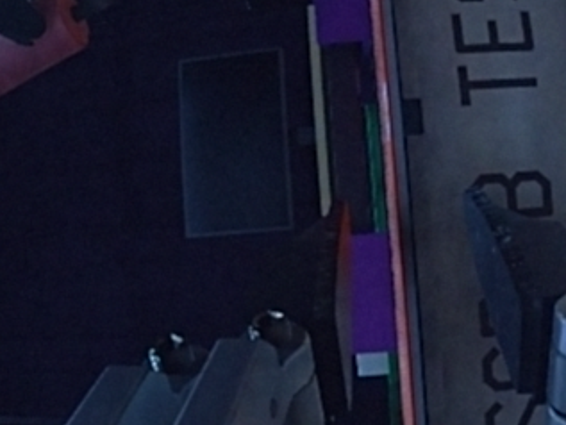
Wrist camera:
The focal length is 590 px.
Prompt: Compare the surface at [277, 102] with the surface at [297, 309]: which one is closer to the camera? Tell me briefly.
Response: Should be the surface at [297, 309].

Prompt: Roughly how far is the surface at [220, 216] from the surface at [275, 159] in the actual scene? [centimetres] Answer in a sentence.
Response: It comes to 23.1 centimetres.

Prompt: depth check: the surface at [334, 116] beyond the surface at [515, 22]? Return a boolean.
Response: True

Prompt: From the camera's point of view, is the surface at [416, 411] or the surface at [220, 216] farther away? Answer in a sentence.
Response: The surface at [220, 216] is deeper.

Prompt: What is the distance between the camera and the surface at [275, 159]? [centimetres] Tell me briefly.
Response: Close to 169.5 centimetres.

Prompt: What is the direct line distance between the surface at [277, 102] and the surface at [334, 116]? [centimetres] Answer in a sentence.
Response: That's roughly 152.5 centimetres.

